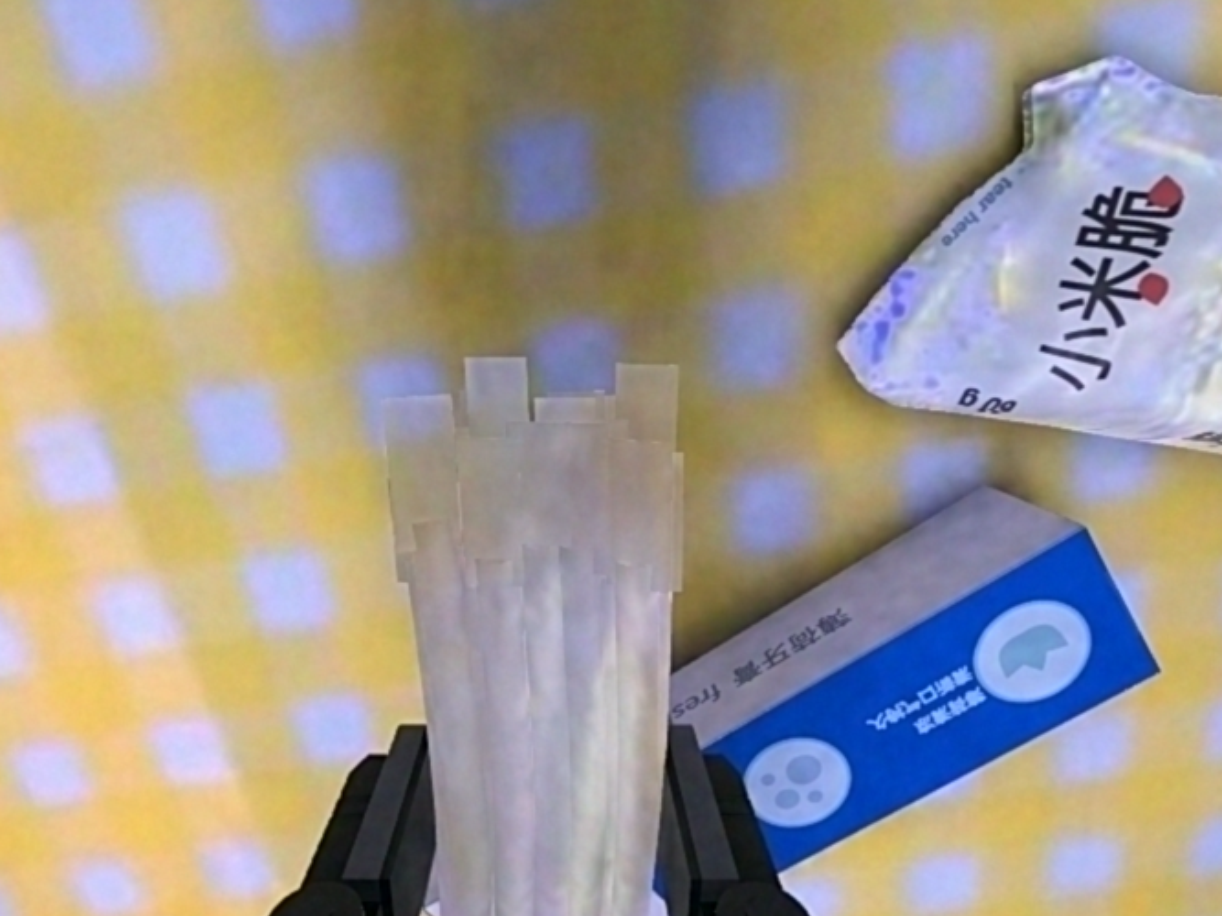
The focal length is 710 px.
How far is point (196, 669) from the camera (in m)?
0.244
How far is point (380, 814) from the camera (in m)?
0.108
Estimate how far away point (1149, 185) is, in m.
0.173
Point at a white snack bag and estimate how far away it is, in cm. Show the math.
Pixel: (1195, 211)
Edges: (1159, 443), (1217, 97)
Apparent span = √((1217 − 1159)² + (443 − 97)²) = 351 px
True span ≈ 8.4 cm
Distance from the camera = focal length × true span ÷ apparent span = 710 × 8.4 ÷ 351 = 17.0 cm
